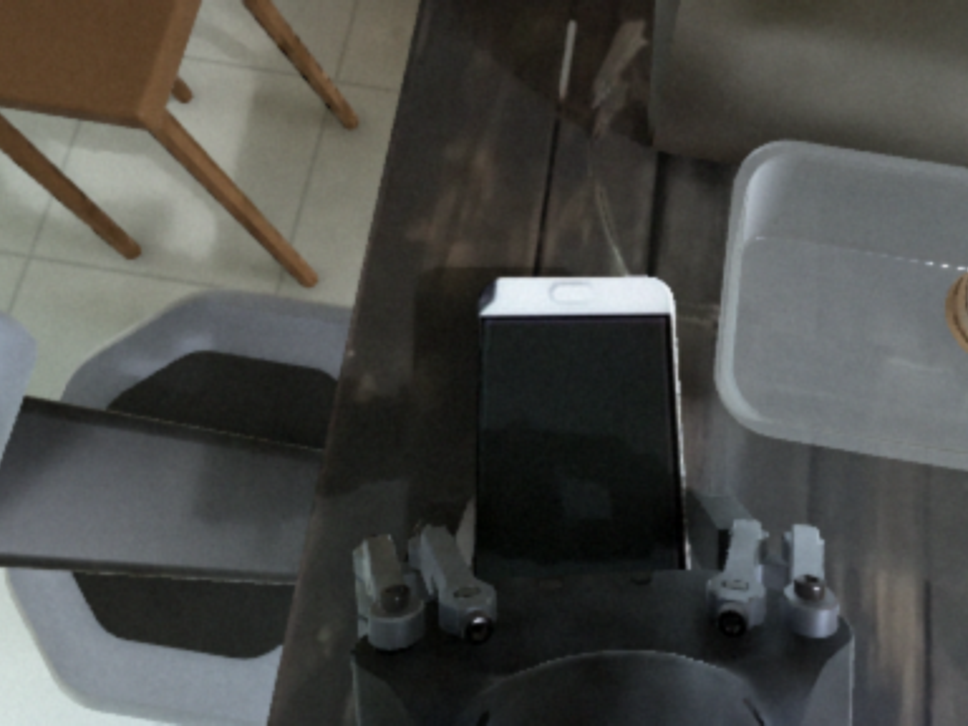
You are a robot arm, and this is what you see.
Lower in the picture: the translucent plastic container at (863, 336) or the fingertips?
the fingertips
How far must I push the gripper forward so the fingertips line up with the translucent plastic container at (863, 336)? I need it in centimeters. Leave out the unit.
5.6
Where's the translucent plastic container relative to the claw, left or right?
right
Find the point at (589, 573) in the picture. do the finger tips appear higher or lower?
higher
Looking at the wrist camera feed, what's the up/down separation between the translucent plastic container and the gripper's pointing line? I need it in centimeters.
up by 5.3
